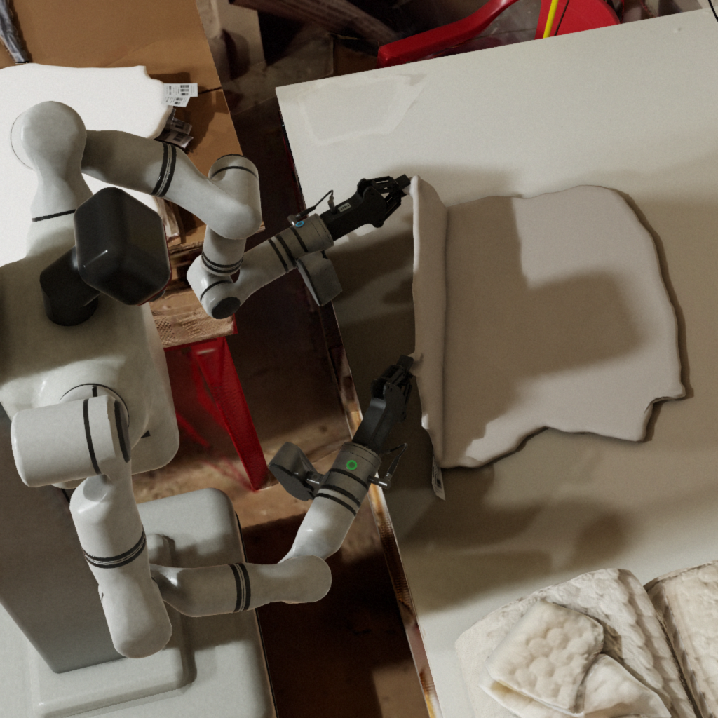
- How far away does the red plastic chair at (444, 36) sit from the point where this was shot?
1. 0.89 m
2. 0.52 m
3. 1.51 m
4. 2.58 m
- 4.
- Compare the depth of the surface at (231, 259) and the surface at (217, 645); which is closer to the camera?
1. the surface at (231, 259)
2. the surface at (217, 645)
- 1.
- whats closer to the camera the surface at (714, 561) or the light grey cloth at (496, 369)
1. the surface at (714, 561)
2. the light grey cloth at (496, 369)
- 1.
- which is nearer, the surface at (94, 159) or the surface at (34, 6)
1. the surface at (34, 6)
2. the surface at (94, 159)
- 2.
- Guess how far the surface at (627, 231) is from the lens.
1. 0.89 m
2. 1.83 m
- 2.
- depth from camera for the surface at (19, 588)
1. 2.94 m
2. 1.77 m
- 2.
